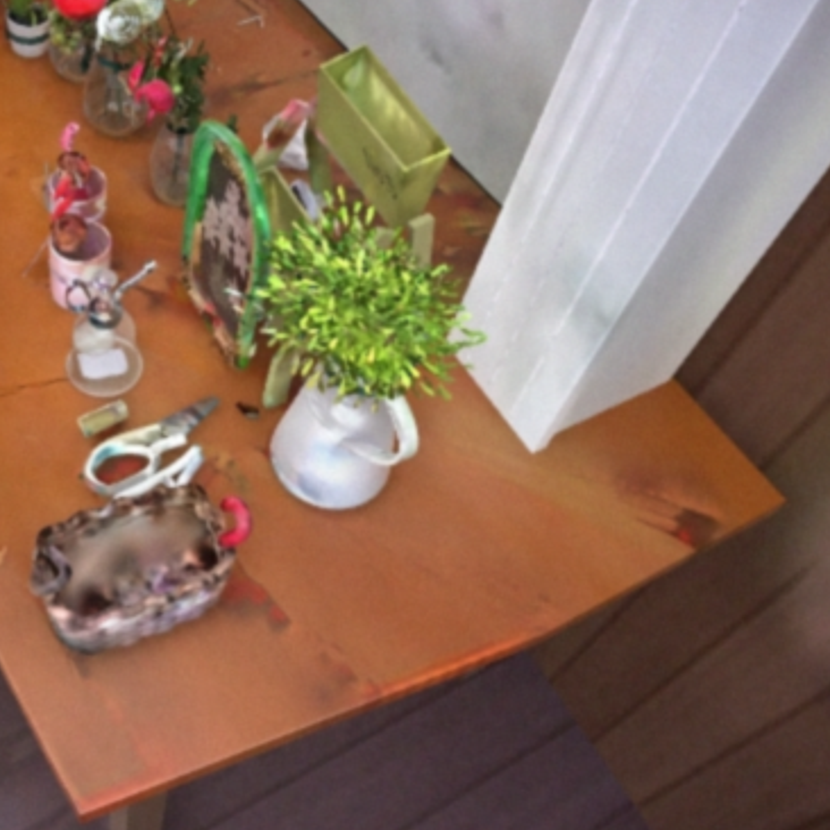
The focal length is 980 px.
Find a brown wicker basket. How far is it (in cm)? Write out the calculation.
Position in the image: (109, 604)
Endpoints: (43, 601), (251, 523)
Span in the image = sqrt((251 - 43)^2 + (601 - 523)^2) = 222 px
Actual span: about 17.8 cm
Depth = focal length * actual span / span in the image = 980 * 17.8 / 222 = 78.6 cm
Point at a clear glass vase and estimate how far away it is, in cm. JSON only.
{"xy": [193, 107], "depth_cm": 108.0}
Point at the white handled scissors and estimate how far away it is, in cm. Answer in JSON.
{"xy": [100, 452], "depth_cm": 95.3}
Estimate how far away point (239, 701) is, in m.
0.84
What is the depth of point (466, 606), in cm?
91.9
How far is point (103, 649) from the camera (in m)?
0.84
